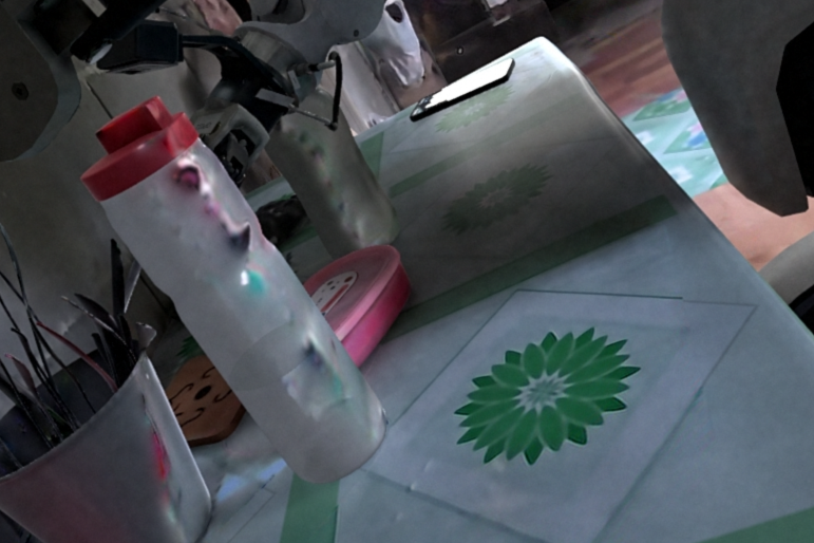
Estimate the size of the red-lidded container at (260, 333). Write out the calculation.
Actual span ≈ 23.4 cm
Edges: (152, 174), (352, 473)
Apparent span = sqrt((352 - 152)^2 + (473 - 174)^2) = 360 px
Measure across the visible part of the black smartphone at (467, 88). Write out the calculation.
Actual span ≈ 16.7 cm
Edges: (410, 114), (514, 67)
Apparent span = sqrt((514 - 410)^2 + (114 - 67)^2) = 114 px
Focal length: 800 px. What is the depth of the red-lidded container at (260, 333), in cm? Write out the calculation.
Distance from the camera = focal length * actual span / apparent span = 800 * 23.4 / 360 = 52.0 cm
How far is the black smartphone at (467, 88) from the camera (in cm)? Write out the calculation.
Distance from the camera = focal length * actual span / apparent span = 800 * 16.7 / 114 = 117.2 cm
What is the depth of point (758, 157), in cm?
59.0
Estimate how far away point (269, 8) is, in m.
0.652
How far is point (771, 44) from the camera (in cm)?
54.1
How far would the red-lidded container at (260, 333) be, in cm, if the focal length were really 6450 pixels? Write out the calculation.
Distance from the camera = focal length * actual span / apparent span = 6450 * 23.4 / 360 = 419.2 cm
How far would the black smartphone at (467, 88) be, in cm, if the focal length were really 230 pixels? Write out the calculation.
Distance from the camera = focal length * actual span / apparent span = 230 * 16.7 / 114 = 33.7 cm
